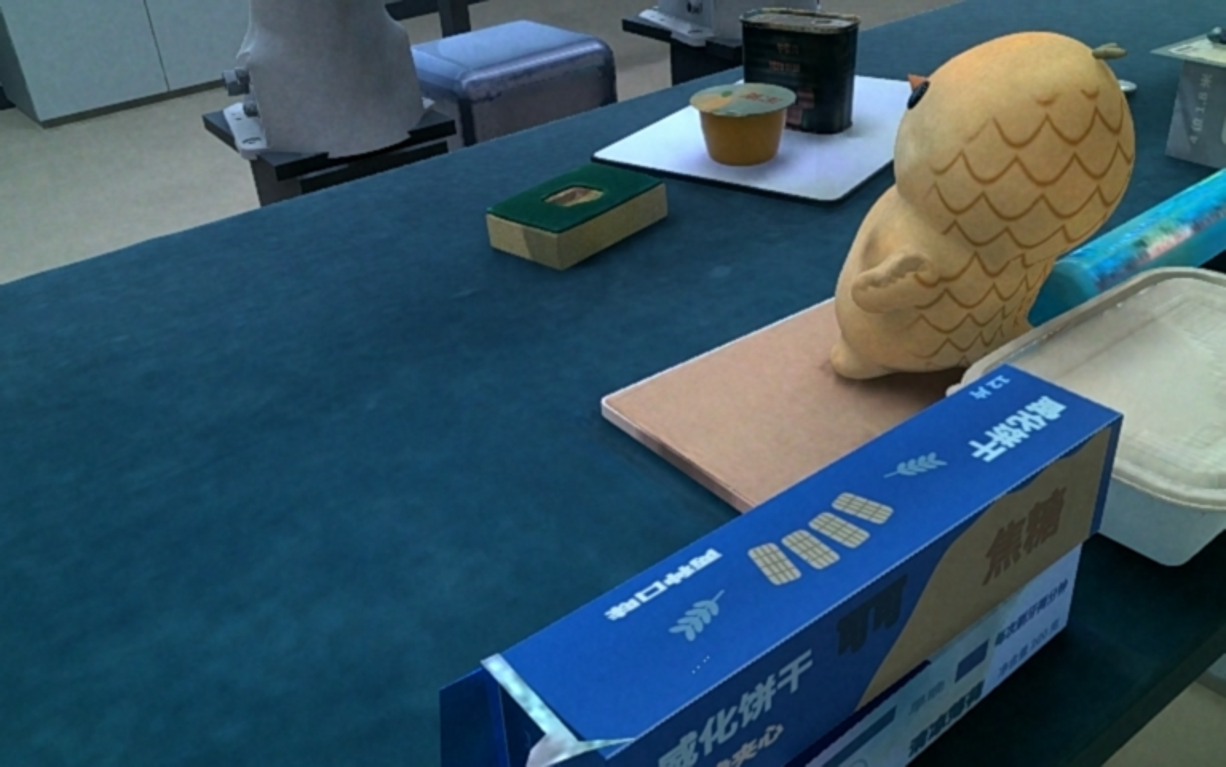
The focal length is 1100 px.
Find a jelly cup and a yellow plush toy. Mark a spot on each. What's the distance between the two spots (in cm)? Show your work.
Jelly cup: pixel (747, 143), depth ≈ 84.2 cm
Yellow plush toy: pixel (952, 259), depth ≈ 49.4 cm
Difference across the image ≈ 13.8 cm
Depth difference = 84.2 - 49.4 = 34.8 cm
Straight-line distance = sqrt(difference across the image^2 + depth difference^2) = sqrt(13.8^2 + 34.8^2) = 37.4 cm
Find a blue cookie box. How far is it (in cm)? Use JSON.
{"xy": [717, 689], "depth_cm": 28.4}
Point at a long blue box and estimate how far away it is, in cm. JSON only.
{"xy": [917, 692], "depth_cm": 35.5}
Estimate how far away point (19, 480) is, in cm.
55.8
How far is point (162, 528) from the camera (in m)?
0.515
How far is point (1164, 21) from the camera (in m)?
1.169
